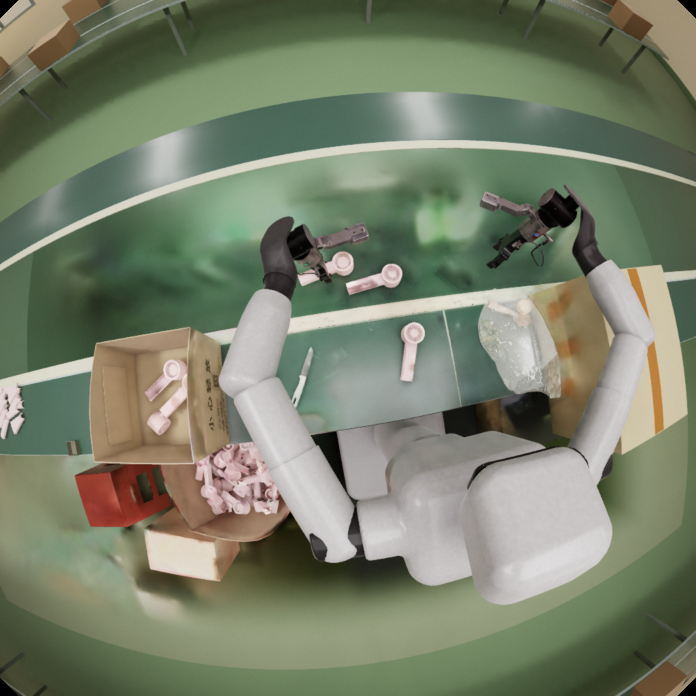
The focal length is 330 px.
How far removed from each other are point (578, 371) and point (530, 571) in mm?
757

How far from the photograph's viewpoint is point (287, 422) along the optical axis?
0.468 m

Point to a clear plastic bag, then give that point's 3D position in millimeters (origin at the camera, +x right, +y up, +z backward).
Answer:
(511, 330), at (496, 53, -918)

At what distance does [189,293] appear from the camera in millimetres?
968

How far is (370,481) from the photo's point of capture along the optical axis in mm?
1365

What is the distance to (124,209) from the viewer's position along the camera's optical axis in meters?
1.003

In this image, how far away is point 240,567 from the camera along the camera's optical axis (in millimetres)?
1551

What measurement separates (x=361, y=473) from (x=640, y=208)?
6.089 ft

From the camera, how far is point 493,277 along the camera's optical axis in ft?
3.240

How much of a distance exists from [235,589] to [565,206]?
7.587ft

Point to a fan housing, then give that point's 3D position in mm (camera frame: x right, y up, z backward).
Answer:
(340, 260), at (-21, 253, -933)

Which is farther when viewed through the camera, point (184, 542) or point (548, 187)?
point (184, 542)

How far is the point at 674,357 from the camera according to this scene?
63.1cm

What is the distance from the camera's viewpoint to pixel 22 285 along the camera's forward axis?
967 millimetres

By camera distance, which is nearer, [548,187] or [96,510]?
[548,187]

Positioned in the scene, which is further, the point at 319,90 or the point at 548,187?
the point at 319,90

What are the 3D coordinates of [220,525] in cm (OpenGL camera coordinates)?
(-56.9, -79.3, -125.2)

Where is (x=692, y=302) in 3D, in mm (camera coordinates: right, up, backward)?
(1747, 232, -1002)

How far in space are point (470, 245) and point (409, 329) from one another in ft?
1.203
